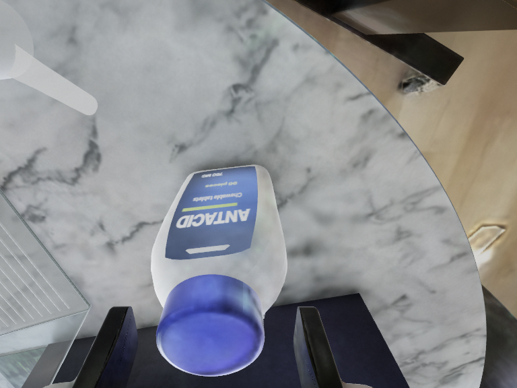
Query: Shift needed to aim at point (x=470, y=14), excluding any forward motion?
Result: Right: 279 mm, up: 117 mm
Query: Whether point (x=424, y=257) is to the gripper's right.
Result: Yes
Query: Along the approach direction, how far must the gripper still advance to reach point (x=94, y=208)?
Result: 126 mm
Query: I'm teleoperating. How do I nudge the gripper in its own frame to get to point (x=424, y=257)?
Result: Right: 168 mm, down: 71 mm, forward: 123 mm
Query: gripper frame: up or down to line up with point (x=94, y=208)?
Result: Down
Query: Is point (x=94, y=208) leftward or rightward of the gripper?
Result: Left
